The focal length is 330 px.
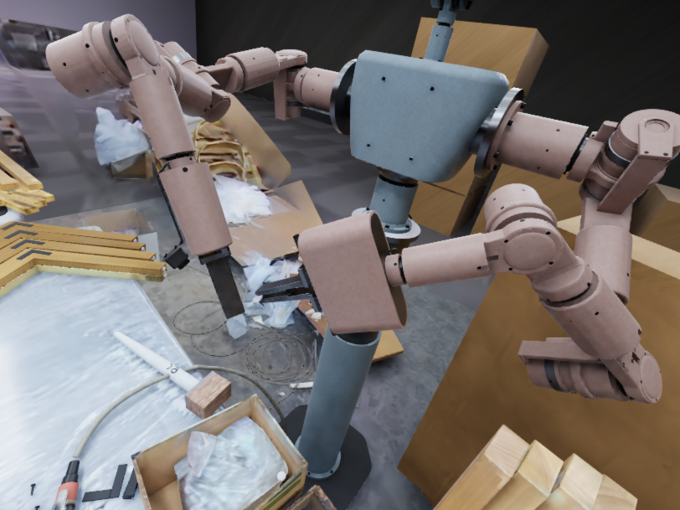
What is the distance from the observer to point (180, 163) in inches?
15.04

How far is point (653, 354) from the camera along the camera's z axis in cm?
65.7

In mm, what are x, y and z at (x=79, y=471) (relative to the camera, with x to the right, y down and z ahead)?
(-511, 424, 595)

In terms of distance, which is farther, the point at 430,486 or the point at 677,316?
the point at 430,486

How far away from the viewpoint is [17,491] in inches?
21.57

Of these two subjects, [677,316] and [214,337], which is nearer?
[677,316]

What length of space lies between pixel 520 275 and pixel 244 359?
1498 millimetres

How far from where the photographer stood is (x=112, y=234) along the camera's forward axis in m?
1.216

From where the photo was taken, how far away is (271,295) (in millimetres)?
462

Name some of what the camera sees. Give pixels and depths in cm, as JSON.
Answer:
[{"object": "wooden mallet", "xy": [200, 399], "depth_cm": 72.6}]

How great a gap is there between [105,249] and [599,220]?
54.87 inches

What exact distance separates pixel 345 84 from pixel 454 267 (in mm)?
592

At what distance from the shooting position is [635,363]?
0.422 metres

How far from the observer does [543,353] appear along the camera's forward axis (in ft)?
1.654

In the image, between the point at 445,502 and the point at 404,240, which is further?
the point at 404,240

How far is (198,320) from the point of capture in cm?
201.8

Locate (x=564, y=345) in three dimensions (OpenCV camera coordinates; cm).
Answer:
(32.1, 13.1, 49.0)

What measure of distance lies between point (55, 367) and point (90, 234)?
607 mm
